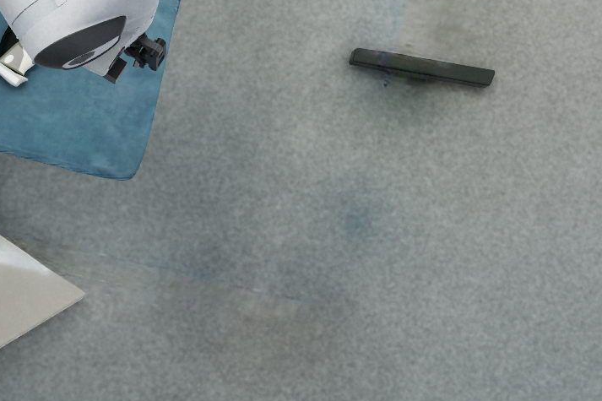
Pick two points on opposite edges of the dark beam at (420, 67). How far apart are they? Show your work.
True span ≈ 33.2 cm
Endpoints: (350, 55), (492, 80)
Span in the image = √((492 − 350)² + (80 − 55)²) = 144 px
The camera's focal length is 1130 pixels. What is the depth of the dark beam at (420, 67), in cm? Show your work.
Depth = focal length × true span / span in the image = 1130 × 33.2 / 144 = 260.5 cm
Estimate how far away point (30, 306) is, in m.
2.321
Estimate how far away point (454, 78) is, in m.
2.569
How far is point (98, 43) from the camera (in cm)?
121.2
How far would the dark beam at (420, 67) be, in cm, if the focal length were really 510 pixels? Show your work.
Depth = focal length × true span / span in the image = 510 × 33.2 / 144 = 117.6 cm
